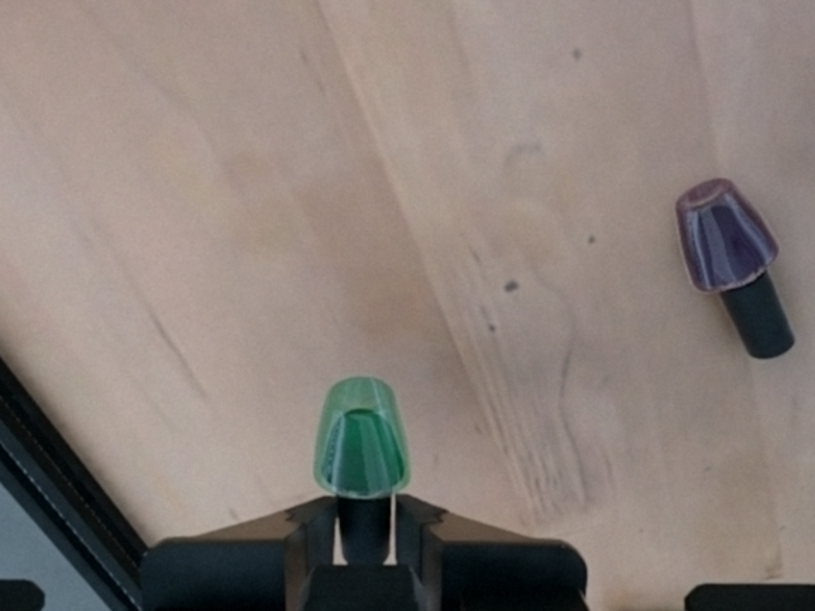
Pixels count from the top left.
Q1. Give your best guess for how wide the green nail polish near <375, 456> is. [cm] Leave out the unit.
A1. 2.3

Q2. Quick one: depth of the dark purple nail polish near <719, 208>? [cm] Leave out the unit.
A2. 19.9

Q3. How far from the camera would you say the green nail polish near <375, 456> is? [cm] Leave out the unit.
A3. 17.4

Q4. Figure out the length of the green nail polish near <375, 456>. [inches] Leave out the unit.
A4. 1.3

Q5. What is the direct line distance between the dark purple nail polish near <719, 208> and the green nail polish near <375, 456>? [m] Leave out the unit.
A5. 0.123

